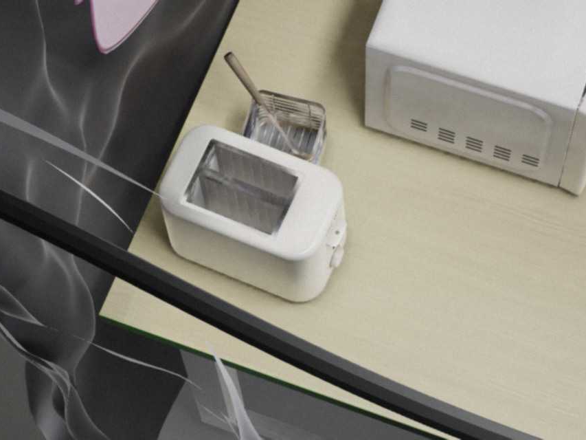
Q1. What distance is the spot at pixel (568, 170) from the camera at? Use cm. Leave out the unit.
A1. 253

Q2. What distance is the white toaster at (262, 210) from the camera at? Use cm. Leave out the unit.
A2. 247

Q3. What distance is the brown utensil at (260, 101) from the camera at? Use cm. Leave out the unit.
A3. 255

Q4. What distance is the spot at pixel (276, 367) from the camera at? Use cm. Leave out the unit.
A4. 253

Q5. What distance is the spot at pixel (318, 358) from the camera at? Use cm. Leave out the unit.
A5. 120

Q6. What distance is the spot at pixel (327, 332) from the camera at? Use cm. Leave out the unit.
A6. 254

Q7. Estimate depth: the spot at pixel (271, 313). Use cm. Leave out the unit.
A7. 256

